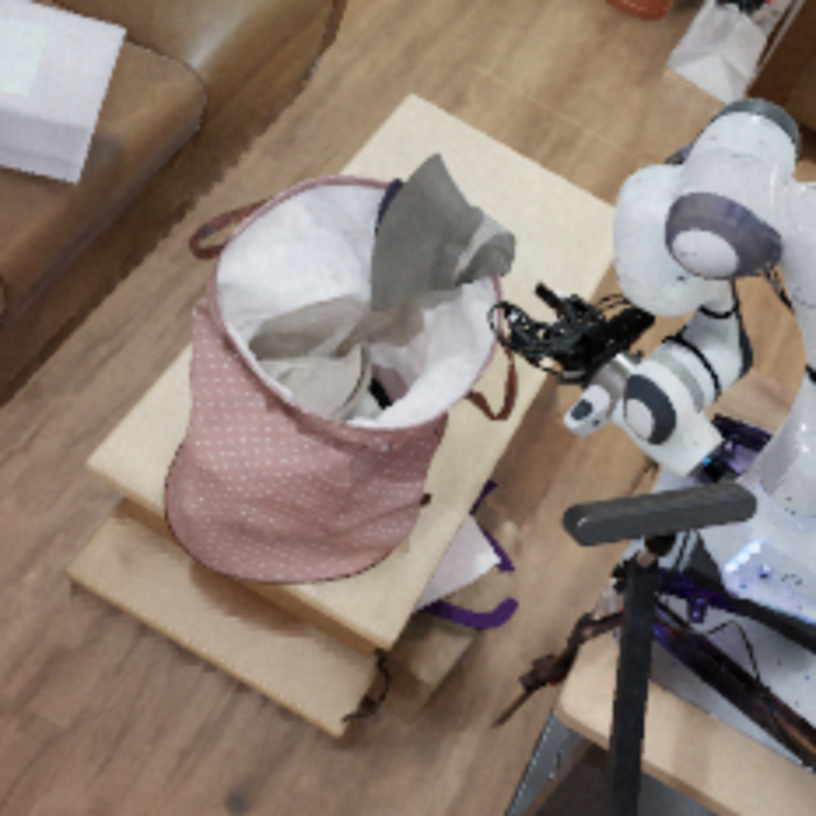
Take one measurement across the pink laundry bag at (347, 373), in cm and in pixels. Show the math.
True span ≈ 57.5 cm
Edges: (326, 581), (368, 178)
Span in the image = √((368 - 326)² + (581 - 178)²) = 405 px
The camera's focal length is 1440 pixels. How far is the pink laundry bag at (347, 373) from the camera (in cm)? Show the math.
Depth = focal length · true span / span in the image = 1440 · 57.5 / 405 = 204.4 cm
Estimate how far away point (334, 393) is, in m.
2.037
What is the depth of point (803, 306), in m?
1.534
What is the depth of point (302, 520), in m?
1.915
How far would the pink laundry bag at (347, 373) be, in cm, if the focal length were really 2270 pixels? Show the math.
Depth = focal length · true span / span in the image = 2270 · 57.5 / 405 = 322.3 cm
